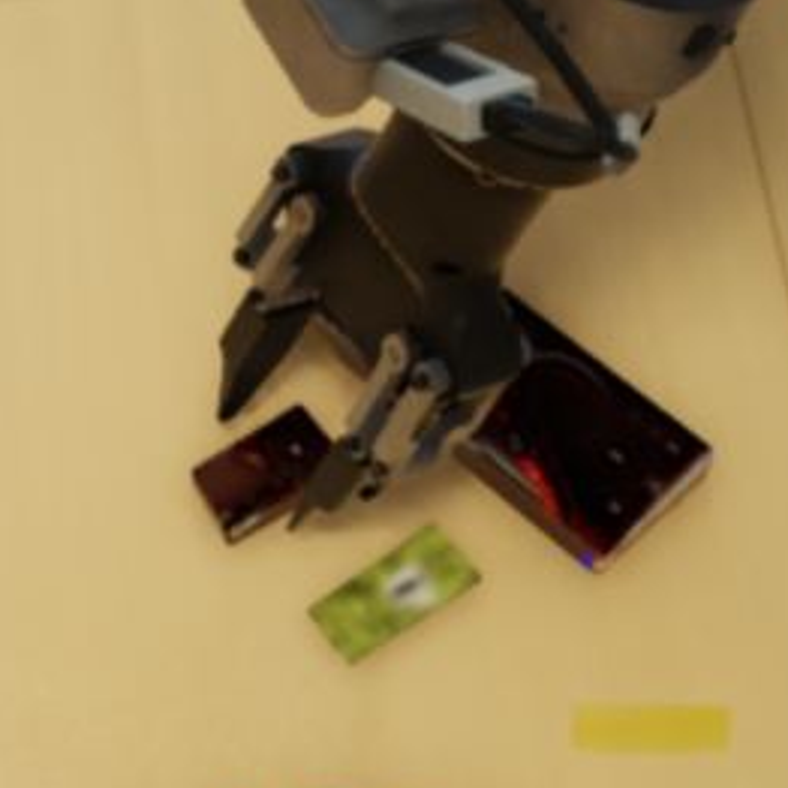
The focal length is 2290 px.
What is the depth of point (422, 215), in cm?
61.5
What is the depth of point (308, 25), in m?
0.52
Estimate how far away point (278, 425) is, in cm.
75.6
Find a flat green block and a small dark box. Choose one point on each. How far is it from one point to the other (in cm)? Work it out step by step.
Flat green block: pixel (338, 615), depth ≈ 73.9 cm
Small dark box: pixel (284, 446), depth ≈ 75.3 cm
Difference in the image plane ≈ 5.7 cm
Depth difference = 75.3 - 73.9 = 1.4 cm
Distance = √(difference in the image plane² + depth difference²) = √(5.7² + 1.4²) = 5.9 cm
